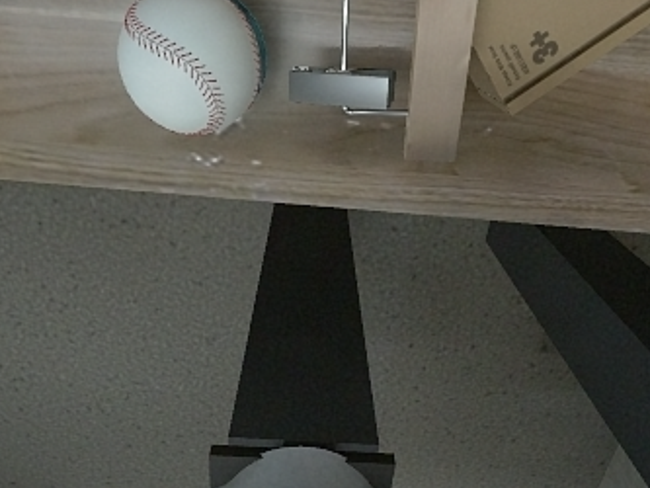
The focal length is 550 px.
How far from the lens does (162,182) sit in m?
0.390

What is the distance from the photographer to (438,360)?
147.8 centimetres

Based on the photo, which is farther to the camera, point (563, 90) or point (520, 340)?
point (520, 340)

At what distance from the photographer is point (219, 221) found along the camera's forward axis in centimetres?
130.4

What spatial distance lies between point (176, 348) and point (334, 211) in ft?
2.222

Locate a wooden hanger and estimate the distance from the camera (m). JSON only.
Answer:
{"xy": [436, 2], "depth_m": 0.274}

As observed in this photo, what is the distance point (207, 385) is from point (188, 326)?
0.197 meters

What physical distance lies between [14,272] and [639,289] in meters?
1.349

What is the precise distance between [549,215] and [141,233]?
1.091 m

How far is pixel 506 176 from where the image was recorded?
1.285ft

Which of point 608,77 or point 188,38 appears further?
point 608,77

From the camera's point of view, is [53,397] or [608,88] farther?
[53,397]

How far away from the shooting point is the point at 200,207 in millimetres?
1289

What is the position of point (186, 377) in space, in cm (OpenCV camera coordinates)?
(-38.4, 37.1, 149.2)

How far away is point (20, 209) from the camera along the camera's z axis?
4.214 ft

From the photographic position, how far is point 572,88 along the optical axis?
0.368 metres

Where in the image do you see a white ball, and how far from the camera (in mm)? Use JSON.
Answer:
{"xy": [178, 82], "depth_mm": 265}

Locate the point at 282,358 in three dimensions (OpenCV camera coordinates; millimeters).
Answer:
(-48, 129, 608)

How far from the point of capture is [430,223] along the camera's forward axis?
1.313 metres
